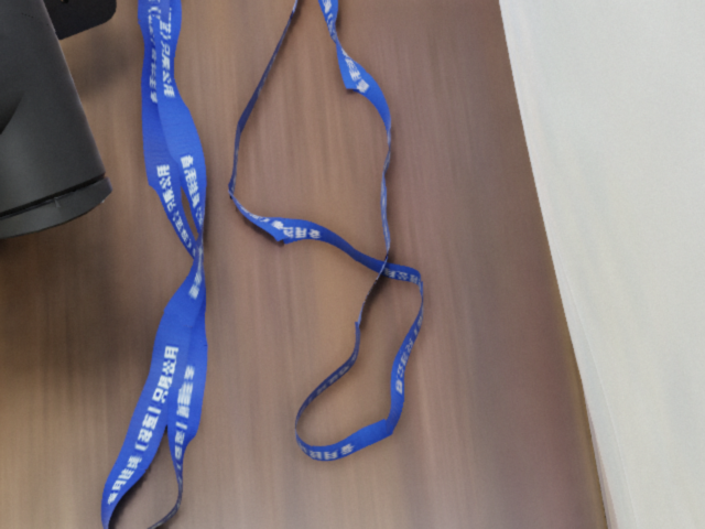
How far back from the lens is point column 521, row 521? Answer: 86.6 cm
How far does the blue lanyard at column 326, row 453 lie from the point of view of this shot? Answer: 87.8 cm
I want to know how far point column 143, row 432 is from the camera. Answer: 89.0 cm
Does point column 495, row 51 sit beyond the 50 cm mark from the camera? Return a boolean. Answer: true
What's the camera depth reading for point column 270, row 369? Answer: 90.9 cm
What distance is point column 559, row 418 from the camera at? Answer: 89.2 cm
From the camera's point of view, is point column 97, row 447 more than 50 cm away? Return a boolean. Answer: true
